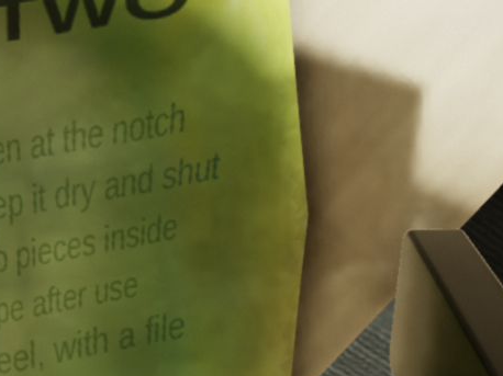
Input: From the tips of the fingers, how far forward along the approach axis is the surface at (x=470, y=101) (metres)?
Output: 0.016
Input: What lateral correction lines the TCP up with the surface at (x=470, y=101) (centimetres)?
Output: 5.1 right
